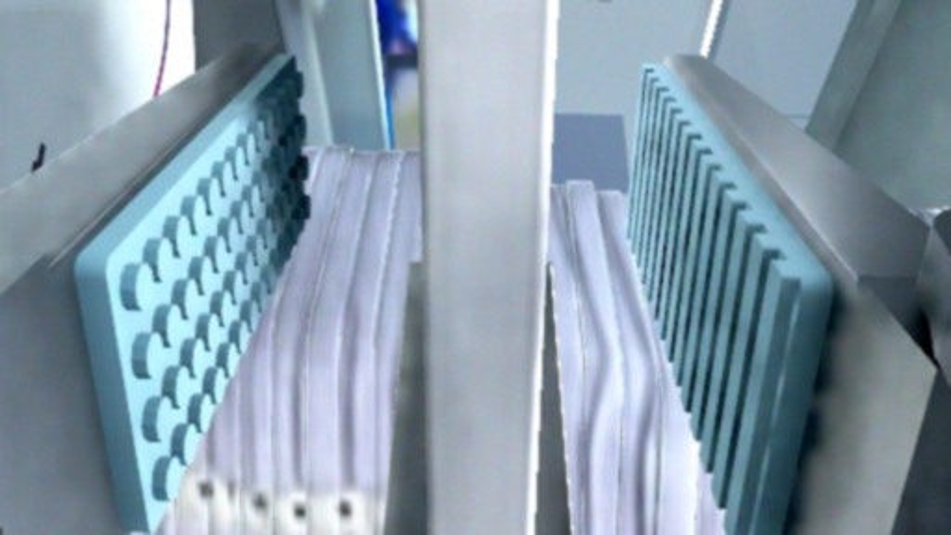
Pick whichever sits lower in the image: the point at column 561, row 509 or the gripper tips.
The point at column 561, row 509.
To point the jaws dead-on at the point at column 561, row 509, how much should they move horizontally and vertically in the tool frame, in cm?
1.7 cm to the right; 8.1 cm down.
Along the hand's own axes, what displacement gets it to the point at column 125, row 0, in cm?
14.5 cm to the left; 2.5 cm down; 26.7 cm forward.
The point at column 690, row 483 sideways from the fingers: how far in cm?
7.4 cm to the right.
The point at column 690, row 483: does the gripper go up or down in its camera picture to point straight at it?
Down.
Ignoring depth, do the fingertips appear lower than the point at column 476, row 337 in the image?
No.
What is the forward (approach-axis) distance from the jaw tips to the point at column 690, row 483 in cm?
Roughly 15.0 cm.
